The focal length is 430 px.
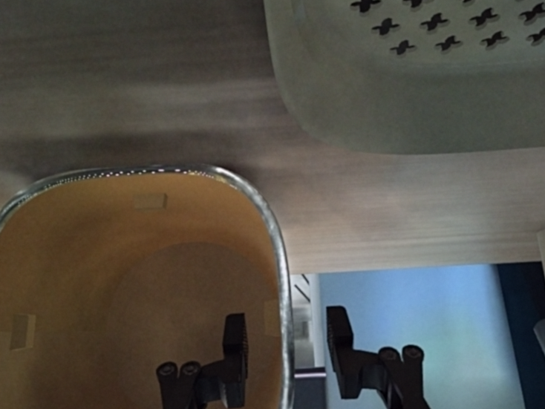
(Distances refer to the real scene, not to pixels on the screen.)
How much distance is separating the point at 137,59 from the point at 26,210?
0.390 feet

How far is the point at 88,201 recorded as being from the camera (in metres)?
0.22

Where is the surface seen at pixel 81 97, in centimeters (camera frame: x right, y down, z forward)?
(-6.5, -3.6, 14.3)

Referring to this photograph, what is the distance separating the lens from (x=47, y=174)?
8.00 inches

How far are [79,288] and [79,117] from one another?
6.01 inches

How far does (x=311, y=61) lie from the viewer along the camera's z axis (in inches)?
4.28

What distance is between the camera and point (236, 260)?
1.025 ft

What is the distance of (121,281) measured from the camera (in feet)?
1.02

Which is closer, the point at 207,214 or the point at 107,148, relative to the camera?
the point at 107,148

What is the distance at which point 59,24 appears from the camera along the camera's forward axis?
0.11m

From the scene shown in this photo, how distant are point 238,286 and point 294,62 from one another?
9.00 inches

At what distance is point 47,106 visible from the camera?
14.7cm

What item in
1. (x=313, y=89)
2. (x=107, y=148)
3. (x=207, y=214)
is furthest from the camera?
(x=207, y=214)

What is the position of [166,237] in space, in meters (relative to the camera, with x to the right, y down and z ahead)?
(-0.077, 0.024, 0.309)

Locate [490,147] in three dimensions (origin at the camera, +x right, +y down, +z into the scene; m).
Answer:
(0.066, -0.017, 0.130)

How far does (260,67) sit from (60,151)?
0.10 metres

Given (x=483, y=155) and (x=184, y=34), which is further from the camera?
(x=483, y=155)

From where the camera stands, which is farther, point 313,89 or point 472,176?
point 472,176

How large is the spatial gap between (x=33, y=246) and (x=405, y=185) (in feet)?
0.66

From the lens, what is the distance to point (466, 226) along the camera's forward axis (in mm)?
336

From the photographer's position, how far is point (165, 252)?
1.038 feet

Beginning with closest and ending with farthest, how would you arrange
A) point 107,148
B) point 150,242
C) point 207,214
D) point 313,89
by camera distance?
point 313,89 → point 107,148 → point 207,214 → point 150,242

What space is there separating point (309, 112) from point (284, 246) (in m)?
0.08
